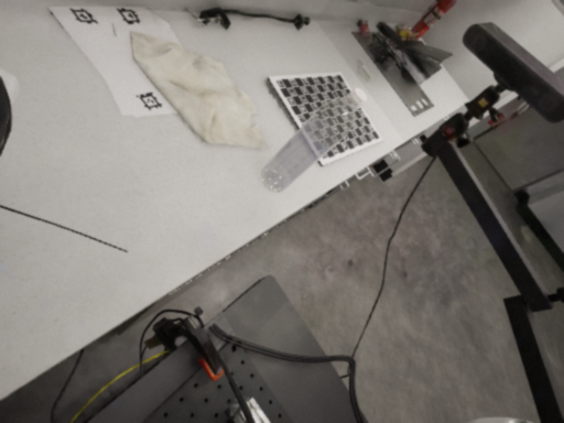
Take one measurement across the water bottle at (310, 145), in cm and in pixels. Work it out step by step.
Real span ≈ 7.1 cm
Endpoints: (296, 131), (322, 157)
Apparent span = √((322 − 296)² + (157 − 131)²) = 37 px
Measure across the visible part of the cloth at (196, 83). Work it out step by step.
Real span ≈ 33.9 cm
Endpoints: (156, 37), (252, 147)
Apparent span = √((252 − 156)² + (147 − 37)²) = 146 px
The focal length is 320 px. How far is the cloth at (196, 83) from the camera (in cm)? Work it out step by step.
Depth = focal length × real span ÷ apparent span = 320 × 33.9 ÷ 146 = 74.3 cm
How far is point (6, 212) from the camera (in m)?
0.438
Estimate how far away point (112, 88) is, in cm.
62.0
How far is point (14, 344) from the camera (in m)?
0.384
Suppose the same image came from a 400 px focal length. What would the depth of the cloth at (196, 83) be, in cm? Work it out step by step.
Depth = focal length × real span ÷ apparent span = 400 × 33.9 ÷ 146 = 92.9 cm
